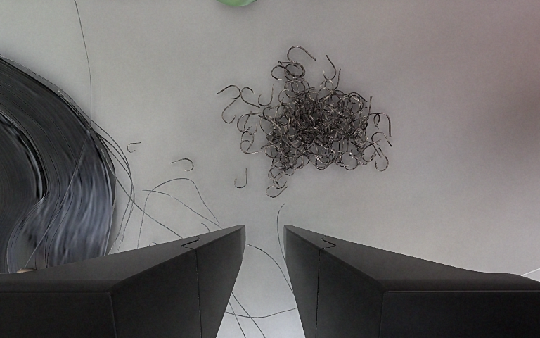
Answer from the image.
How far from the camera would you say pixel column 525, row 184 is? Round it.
It's 5 inches away.
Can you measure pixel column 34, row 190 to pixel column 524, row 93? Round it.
Roughly 14 inches in a straight line.
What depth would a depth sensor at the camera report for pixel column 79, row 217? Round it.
Around 5 inches.
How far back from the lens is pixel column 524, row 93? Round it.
It's roughly 5 inches from the lens.
